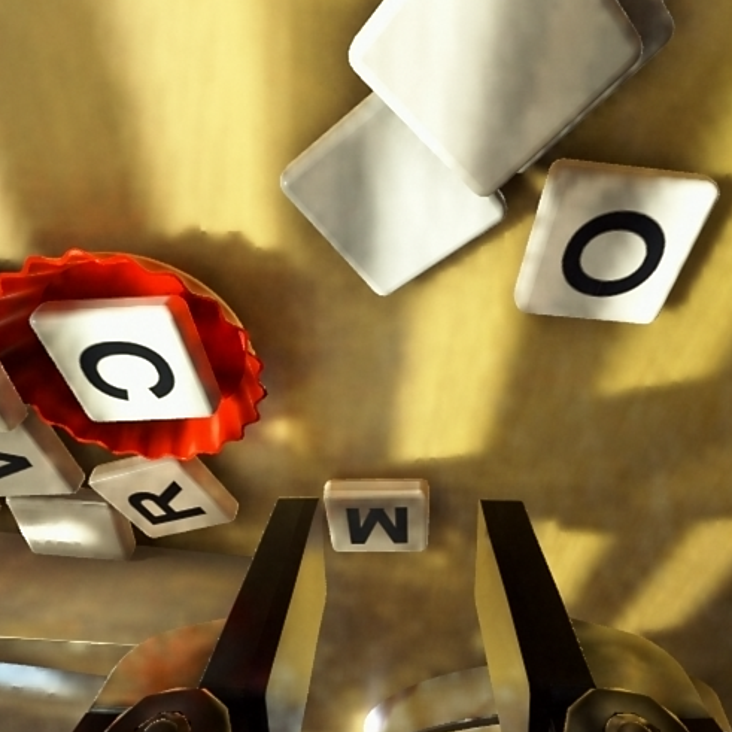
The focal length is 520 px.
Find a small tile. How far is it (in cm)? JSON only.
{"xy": [377, 519], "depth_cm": 9.6}
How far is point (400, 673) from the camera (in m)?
0.154
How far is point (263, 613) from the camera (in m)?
0.064
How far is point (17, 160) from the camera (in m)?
0.058
